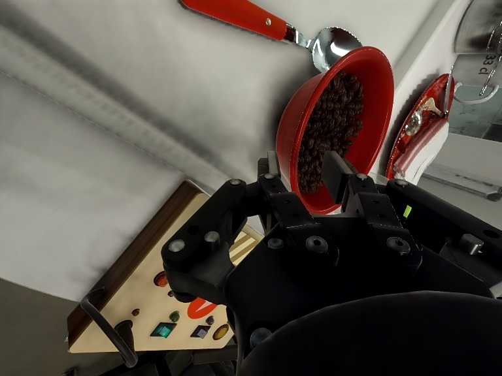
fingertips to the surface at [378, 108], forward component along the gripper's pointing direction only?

approx. 4.5 in

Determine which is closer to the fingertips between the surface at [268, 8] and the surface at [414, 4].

the surface at [268, 8]

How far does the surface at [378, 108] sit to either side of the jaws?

right by 4.2 in

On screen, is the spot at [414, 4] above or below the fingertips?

above

